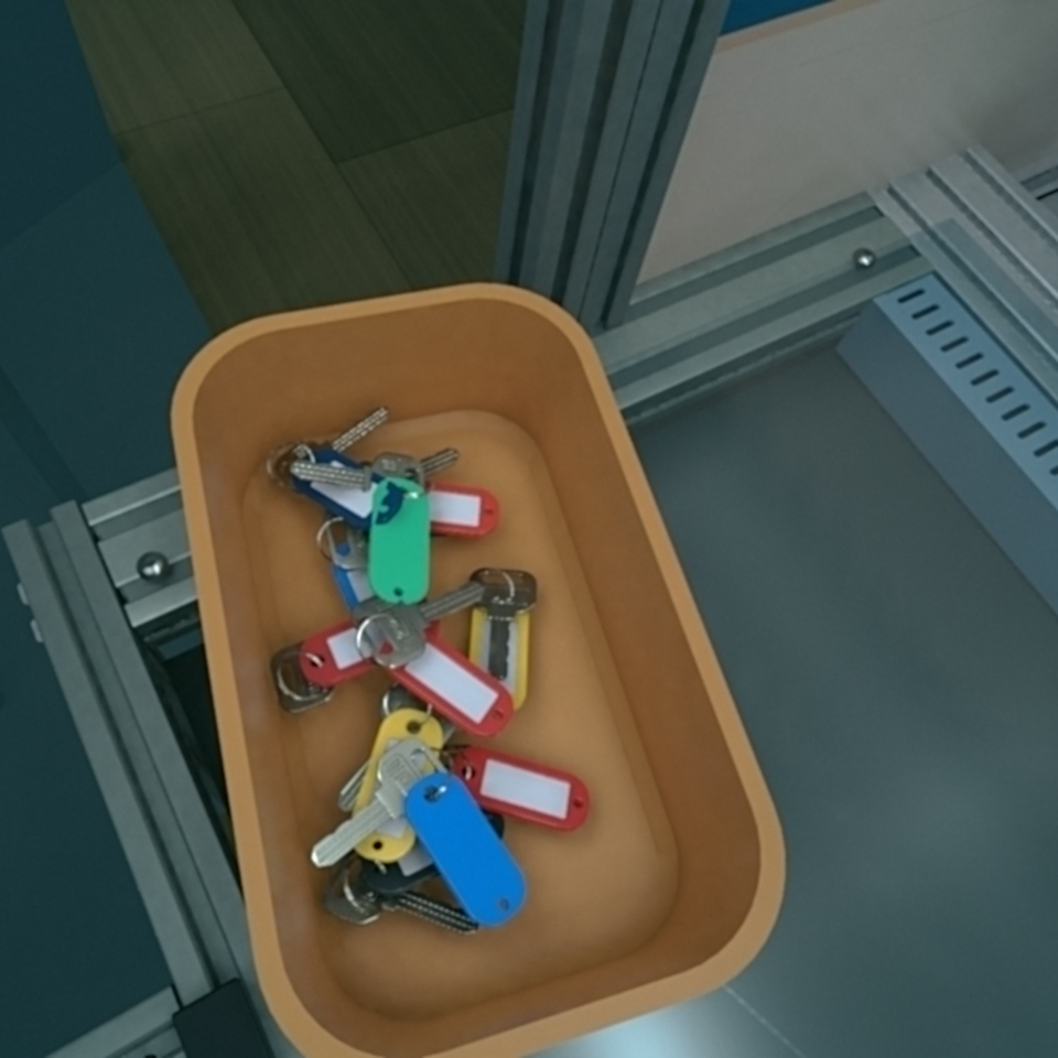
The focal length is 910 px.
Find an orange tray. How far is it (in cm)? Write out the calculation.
Position in the image: (401, 810)
Edges: (422, 292), (542, 1048)
Size in the image = √((542 − 422)² + (1048 − 292)²) = 765 px
Actual size ≈ 24.9 cm
Depth = focal length × actual size ÷ size in the image = 910 × 24.9 ÷ 765 = 29.6 cm
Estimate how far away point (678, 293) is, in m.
0.452
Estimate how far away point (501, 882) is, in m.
0.289
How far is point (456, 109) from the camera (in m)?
1.587
